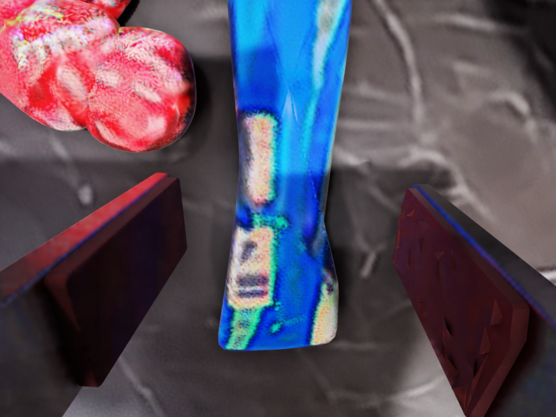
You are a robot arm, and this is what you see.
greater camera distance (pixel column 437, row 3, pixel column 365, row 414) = Pixel column 365, row 414.
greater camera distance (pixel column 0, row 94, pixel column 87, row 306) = Pixel column 0, row 94.
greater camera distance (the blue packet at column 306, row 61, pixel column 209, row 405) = Pixel column 209, row 405.
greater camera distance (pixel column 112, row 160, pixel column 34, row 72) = Pixel column 112, row 160.
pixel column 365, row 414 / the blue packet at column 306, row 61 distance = 13 centimeters.
